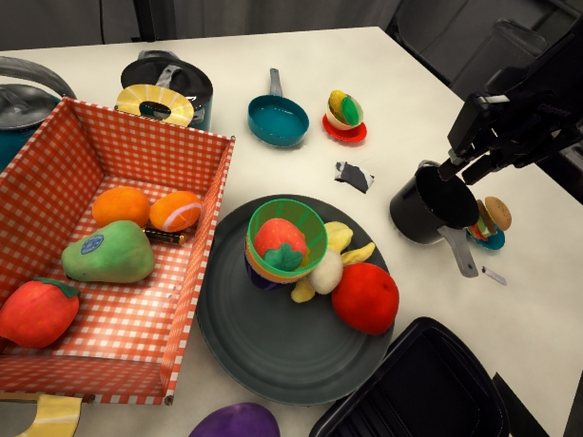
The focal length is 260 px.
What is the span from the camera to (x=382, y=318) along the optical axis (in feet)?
0.928

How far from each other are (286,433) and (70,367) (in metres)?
0.209

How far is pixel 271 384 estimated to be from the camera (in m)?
0.274

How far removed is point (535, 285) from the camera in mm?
474

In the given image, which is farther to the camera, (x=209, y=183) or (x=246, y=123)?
(x=246, y=123)

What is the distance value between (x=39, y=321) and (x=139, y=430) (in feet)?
0.431

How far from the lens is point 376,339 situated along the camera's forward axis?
0.318 m

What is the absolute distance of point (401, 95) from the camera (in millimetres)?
682

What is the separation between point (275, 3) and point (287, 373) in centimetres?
136.4

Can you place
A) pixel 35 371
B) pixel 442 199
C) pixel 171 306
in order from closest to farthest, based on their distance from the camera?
pixel 35 371 → pixel 171 306 → pixel 442 199

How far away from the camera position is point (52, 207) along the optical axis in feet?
0.868

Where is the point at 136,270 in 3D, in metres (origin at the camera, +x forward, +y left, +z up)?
(0.259, 0.155, -0.051)

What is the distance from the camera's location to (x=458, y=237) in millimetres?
372

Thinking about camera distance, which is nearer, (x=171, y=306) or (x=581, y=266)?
(x=171, y=306)

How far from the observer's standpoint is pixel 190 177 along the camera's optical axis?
1.132 ft

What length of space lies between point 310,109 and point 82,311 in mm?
496

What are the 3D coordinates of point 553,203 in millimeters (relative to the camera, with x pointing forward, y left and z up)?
(629, -642, 37)
